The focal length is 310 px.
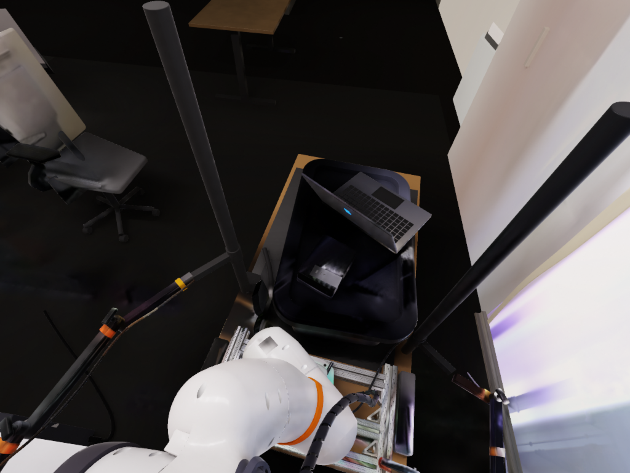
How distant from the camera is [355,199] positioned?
1059 mm

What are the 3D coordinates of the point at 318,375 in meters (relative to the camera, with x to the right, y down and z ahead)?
(0.007, 0.243, 0.539)

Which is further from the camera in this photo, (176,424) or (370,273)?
(370,273)

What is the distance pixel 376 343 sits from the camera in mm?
949

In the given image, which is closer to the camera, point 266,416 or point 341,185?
point 266,416

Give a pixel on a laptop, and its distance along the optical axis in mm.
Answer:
(367, 203), 1050 mm

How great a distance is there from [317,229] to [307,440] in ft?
2.064

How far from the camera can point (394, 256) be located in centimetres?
96.5

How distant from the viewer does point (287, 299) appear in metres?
0.819

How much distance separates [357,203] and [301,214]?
0.649 ft

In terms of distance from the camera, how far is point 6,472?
31.23 inches

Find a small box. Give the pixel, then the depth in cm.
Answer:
[318,278], 83.0 cm

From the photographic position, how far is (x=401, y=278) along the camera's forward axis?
89.9 centimetres

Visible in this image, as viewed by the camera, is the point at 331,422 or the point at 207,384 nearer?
the point at 207,384

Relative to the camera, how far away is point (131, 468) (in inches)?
10.04

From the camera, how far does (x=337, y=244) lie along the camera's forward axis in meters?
0.902

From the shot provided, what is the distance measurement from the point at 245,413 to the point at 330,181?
924 mm

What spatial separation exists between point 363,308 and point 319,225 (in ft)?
0.998

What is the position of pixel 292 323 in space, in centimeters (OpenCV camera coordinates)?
(-5.8, 22.7, 80.1)
